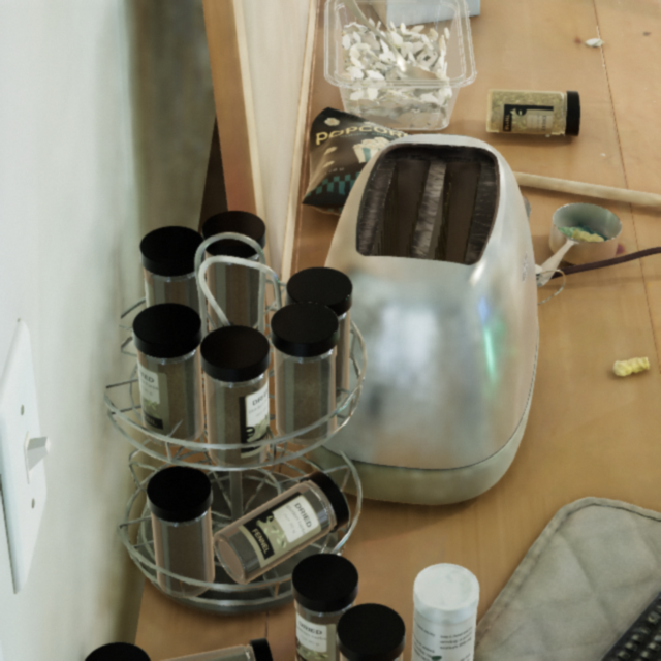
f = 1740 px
Depth of the spice rack @ column 252, row 494 from the viewer?
[A] 0.9 meters
[B] 0.5 meters
[C] 0.6 meters
[D] 1.3 meters
D
Which is farther from the spot the photo was taken from, the pale yellow lumpy cylinder @ column 632, row 367 or the spot at column 161, row 436?
[A] the pale yellow lumpy cylinder @ column 632, row 367
[B] the spot at column 161, row 436
A
depth check: the spot at column 608, row 302 vs the spot at column 12, row 134, which is farther
[A] the spot at column 12, row 134
[B] the spot at column 608, row 302
B
Does the spot at column 617, row 366 fall at a range of less than 0.7 meters from the camera?
[A] Yes
[B] No
B
What distance is the spot at column 431, row 303 from the camera at?
[A] 0.6 meters
[B] 1.2 meters
B
Has the spot at column 506, row 467 got more than 2 meters of space between it and the camera?
[A] Yes
[B] No
B
Tell me the distance from the viewpoint to the spot at column 545, row 365.
[A] 2.5 meters
[B] 1.4 meters
[C] 4.2 meters
B
dist the spice rack @ column 252, row 494 to the pale yellow lumpy cylinder @ column 632, row 367?
[A] 1.1 meters
[B] 0.2 meters
[C] 0.3 meters
[D] 0.6 meters
C
